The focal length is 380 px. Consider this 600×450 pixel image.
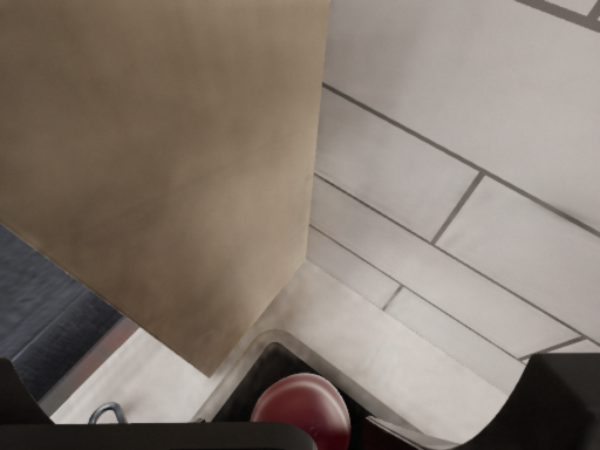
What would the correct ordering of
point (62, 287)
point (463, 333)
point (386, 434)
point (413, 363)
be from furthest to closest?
point (62, 287) → point (413, 363) → point (463, 333) → point (386, 434)

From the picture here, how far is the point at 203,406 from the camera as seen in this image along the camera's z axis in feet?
0.531

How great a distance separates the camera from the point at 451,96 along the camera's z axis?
0.081 m

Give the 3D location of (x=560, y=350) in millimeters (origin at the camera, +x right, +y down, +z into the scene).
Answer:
(84, 40, 122)

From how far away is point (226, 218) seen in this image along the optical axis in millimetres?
100

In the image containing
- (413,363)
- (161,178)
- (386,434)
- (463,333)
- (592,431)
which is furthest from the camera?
(413,363)

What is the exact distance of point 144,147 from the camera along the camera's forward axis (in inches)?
2.47

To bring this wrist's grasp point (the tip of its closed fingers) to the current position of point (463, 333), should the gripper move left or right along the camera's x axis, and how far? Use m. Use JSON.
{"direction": "right", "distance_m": 0.072}

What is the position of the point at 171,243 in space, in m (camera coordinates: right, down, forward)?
(-0.029, 0.004, 0.085)

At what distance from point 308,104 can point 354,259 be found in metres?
0.083

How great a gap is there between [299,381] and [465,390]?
81 millimetres

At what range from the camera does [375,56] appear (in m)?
0.085

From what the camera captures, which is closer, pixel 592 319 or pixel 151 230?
pixel 151 230

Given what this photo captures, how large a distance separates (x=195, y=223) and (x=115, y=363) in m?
0.120

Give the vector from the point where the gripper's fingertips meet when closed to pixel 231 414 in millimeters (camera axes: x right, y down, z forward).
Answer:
(-23, 1, 12)

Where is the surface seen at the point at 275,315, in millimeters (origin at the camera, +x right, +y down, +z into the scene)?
(-12, 44, 185)

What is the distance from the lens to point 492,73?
0.072 m

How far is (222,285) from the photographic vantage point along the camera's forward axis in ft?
0.404

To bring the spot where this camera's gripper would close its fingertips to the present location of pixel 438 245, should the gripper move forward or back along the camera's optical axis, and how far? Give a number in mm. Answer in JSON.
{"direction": "back", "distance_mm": 27}

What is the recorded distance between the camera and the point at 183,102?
2.51 inches

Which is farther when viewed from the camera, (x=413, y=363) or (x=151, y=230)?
(x=413, y=363)

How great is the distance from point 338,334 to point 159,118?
0.144m

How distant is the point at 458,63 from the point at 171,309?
0.090m

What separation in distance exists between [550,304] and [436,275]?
1.38 inches

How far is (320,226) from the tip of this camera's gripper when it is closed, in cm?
8.0

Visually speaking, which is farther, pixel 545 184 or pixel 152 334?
pixel 152 334

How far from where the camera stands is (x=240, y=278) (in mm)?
134
